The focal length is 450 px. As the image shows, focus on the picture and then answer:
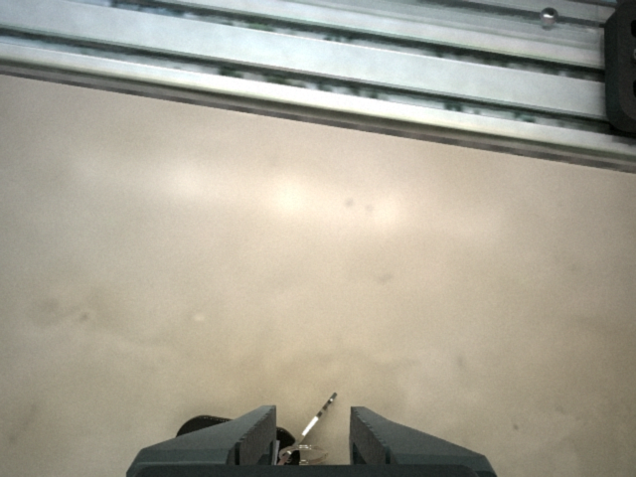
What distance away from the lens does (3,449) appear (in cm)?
18.2

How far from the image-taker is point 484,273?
0.689 feet

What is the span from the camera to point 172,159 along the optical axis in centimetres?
21.7

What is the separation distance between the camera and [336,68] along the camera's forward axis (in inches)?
9.17

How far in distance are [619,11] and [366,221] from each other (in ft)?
0.562

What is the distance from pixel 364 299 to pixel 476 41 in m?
0.151

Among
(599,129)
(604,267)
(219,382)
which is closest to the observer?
(219,382)

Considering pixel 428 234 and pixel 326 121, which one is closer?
pixel 428 234

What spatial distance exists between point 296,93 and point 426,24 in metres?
0.081

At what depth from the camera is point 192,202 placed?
8.35 inches

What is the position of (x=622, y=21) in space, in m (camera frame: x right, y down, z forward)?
(0.155, -0.110, 0.231)

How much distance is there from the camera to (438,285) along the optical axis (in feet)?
0.681

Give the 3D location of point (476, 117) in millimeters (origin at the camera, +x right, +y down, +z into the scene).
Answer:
(80, -61, 230)

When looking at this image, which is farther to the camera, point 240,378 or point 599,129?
point 599,129

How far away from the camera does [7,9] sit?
0.761 ft

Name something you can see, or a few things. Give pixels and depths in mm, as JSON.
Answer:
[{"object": "keys", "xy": [285, 443], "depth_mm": 180}]

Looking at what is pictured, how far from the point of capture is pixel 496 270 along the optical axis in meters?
0.211

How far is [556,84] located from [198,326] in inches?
8.50
